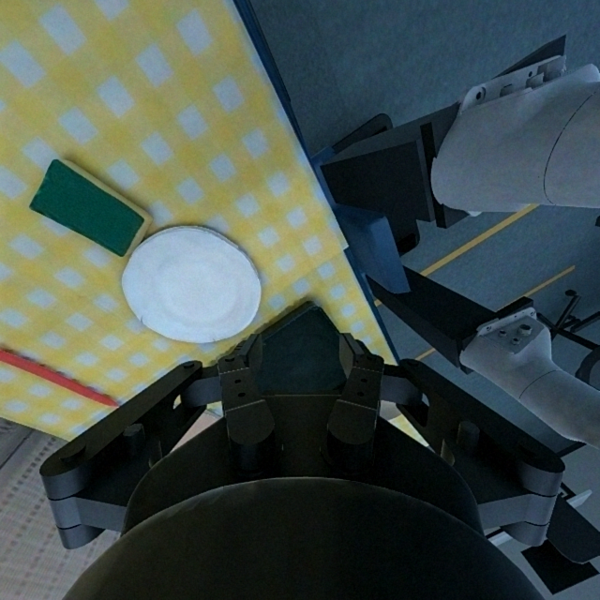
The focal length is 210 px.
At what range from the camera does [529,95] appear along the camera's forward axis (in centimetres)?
23.3

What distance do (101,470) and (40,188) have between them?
1.122ft

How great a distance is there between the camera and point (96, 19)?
0.21 meters

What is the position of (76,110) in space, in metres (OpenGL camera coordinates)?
(-0.249, 0.211, -0.235)

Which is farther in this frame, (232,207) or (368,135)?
(368,135)

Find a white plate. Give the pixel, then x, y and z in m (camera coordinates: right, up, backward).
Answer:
(170, 291), at (-0.213, 0.015, -0.345)

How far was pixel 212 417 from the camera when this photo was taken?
49.0 centimetres

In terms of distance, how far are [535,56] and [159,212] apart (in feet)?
1.83

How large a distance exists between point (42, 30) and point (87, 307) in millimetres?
317

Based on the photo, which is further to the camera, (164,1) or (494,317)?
(494,317)

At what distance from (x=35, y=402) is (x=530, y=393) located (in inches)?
38.92

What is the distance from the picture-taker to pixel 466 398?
0.08 m

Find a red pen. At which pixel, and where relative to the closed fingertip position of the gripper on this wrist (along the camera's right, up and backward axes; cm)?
(13, 359), offset (-45.6, -6.1, -18.2)

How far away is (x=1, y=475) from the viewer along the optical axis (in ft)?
1.36

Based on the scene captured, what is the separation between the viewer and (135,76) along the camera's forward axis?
23.2cm

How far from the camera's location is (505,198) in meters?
0.28

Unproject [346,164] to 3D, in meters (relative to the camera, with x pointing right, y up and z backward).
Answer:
(0.125, 0.365, -0.567)

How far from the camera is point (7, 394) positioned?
0.37 meters

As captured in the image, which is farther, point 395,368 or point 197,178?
point 197,178
